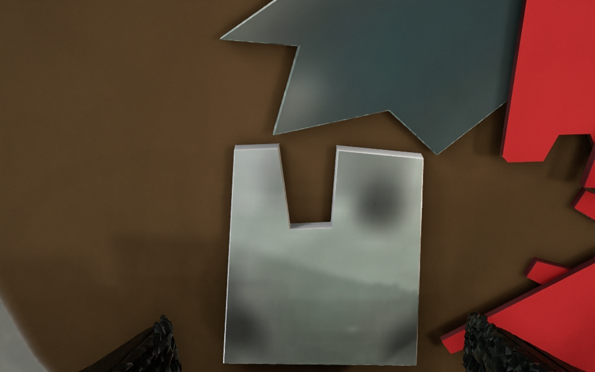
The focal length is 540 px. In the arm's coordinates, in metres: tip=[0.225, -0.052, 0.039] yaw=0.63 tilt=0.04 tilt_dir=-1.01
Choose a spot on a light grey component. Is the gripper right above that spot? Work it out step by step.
Light grey component: pixel (348, 309)
Where the gripper would land: (320, 309)
Offset right in the picture ≈ 0.008 m
Offset up in the picture ≈ 0.001 m
Picture right, in the arm's axes = (cos(yaw), sin(yaw)) = (cos(0.63), sin(0.63)) = (0.808, 0.589)
Picture up, in the arm's axes = (-sin(yaw), cos(yaw)) = (-0.589, 0.808)
Move = offset right × picture right + offset up × picture up = 0.008 × (0.808, 0.589) + 0.001 × (-0.589, 0.808) = (0.006, 0.006) m
New position = tip + move = (0.225, -0.052) + (0.006, 0.006) = (0.231, -0.046) m
Length of the move = √(0.006² + 0.006²) = 0.008 m
Lined up (within 0.02 m)? 0.008 < 0.02, so yes
